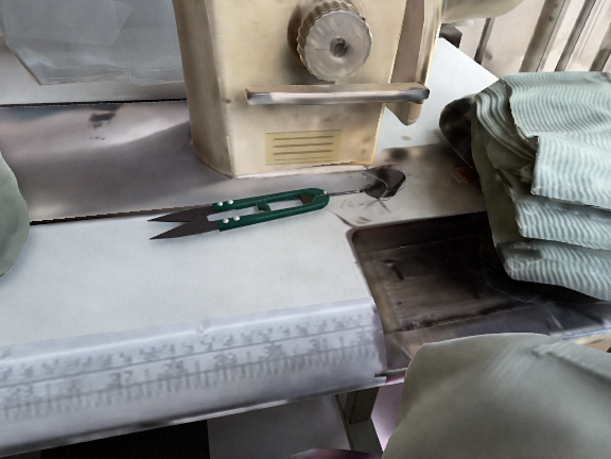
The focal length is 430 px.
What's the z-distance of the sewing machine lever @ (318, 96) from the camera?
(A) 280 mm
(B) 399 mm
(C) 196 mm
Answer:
A
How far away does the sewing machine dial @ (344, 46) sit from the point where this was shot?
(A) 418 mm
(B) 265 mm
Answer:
B
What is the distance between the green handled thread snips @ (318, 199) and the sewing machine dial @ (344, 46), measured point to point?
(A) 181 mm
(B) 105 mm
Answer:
B
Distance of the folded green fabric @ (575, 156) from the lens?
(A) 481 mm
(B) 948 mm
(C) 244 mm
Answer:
C
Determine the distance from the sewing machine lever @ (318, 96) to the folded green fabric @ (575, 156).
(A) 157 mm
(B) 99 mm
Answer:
A
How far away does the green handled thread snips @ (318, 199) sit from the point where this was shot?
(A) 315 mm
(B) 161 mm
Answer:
A
